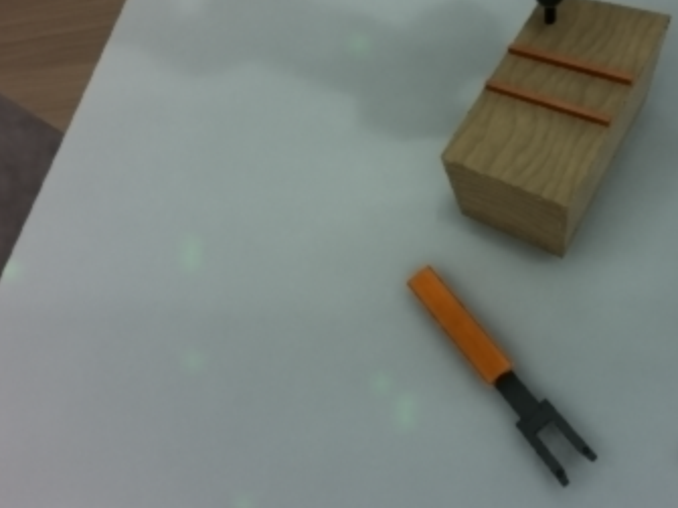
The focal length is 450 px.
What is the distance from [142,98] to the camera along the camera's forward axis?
368 millimetres

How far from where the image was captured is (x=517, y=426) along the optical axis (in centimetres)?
17.3

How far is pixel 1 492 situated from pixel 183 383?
11.0 centimetres

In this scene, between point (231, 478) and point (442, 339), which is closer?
point (442, 339)

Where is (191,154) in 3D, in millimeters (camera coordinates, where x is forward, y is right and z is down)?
(323, -87, -67)

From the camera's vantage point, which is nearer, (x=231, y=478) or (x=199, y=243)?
(x=231, y=478)

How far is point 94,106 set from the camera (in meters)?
0.387

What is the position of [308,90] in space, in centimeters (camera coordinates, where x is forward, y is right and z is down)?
(30.3, -1.2, -10.8)

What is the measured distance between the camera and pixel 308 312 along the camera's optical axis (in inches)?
9.51

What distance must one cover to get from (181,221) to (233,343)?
92mm

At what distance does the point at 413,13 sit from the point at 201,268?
21.1cm

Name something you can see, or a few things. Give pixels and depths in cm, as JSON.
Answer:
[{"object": "fork", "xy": [486, 361], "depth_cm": 18.0}, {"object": "case", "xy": [537, 132], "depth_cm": 16.3}]

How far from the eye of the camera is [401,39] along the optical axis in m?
0.287

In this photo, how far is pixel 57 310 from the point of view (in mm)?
316

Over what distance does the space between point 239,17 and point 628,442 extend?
0.374 meters

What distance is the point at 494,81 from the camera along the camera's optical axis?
6.93 inches

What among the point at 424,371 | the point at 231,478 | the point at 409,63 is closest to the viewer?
the point at 424,371

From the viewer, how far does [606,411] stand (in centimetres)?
16.4
